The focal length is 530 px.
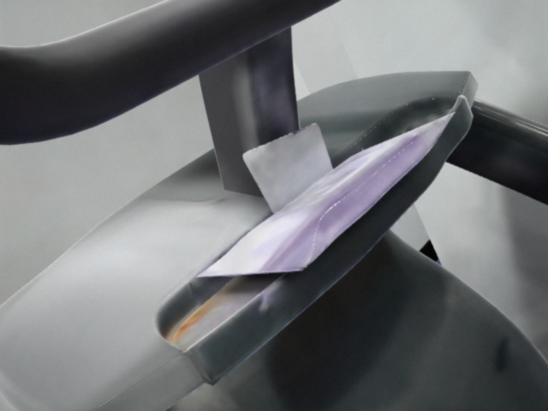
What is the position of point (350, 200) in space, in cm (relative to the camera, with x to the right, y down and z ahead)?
(5.6, -0.3, 38.4)

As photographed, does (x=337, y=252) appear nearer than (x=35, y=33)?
Yes

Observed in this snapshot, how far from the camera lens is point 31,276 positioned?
1.215 m

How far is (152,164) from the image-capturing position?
1.418m

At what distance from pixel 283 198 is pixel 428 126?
0.138 metres

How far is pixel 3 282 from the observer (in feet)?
3.871

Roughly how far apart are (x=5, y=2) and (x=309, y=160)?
108.0cm

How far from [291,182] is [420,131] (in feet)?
0.386

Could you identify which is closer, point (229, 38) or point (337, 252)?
point (229, 38)

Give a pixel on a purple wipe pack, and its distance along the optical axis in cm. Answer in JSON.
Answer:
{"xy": [333, 198], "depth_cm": 38.6}

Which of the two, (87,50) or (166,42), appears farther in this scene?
(166,42)

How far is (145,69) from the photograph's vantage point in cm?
23.2

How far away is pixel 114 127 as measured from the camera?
1360 mm

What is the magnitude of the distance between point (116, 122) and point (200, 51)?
118.1 cm

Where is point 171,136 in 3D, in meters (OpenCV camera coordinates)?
(-0.282, -0.190, 1.458)

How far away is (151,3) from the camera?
56.99 inches

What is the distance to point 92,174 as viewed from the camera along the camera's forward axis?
4.319 ft

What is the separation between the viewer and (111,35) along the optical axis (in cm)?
22.6
